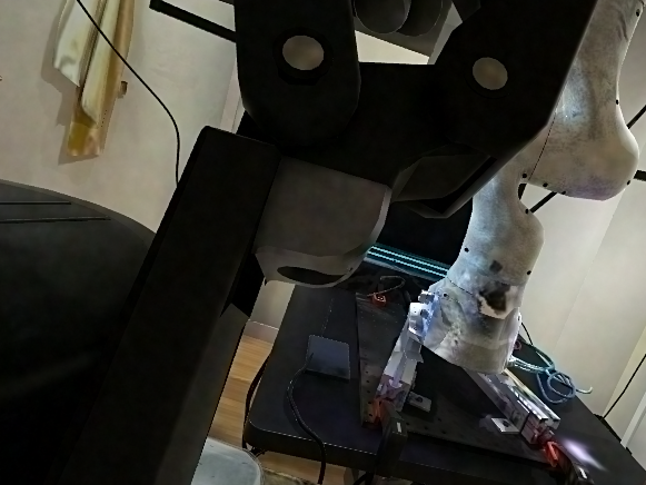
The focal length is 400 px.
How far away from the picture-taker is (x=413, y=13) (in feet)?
0.52

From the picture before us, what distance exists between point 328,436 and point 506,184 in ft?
1.29

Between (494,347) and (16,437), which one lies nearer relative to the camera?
(16,437)

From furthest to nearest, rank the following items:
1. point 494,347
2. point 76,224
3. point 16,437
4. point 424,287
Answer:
point 424,287 → point 494,347 → point 76,224 → point 16,437

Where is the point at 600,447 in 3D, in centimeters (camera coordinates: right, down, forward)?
(44.7, 32.7, 58.4)

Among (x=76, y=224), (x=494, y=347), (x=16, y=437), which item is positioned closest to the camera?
(x=16, y=437)

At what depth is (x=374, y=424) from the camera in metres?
0.50

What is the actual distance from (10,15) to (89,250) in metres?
1.93

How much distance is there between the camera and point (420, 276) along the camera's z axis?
0.95 metres

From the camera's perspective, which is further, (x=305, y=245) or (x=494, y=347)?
(x=494, y=347)

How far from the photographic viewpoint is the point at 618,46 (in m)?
0.45

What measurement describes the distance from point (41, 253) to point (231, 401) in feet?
6.10

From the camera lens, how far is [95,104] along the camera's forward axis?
5.625 feet

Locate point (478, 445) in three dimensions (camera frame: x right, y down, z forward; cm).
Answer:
(20.9, 26.6, 50.5)

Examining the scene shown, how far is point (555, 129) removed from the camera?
0.49 metres

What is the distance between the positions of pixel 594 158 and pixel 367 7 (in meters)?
0.47

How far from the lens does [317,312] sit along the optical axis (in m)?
0.81

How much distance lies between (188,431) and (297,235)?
2.1 centimetres

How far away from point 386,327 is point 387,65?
78.2 cm

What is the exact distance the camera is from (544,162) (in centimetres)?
50.2

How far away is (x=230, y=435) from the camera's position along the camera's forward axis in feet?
5.15

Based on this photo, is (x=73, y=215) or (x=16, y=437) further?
(x=73, y=215)

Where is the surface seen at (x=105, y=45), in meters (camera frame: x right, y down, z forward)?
(-0.797, -0.749, 1.672)
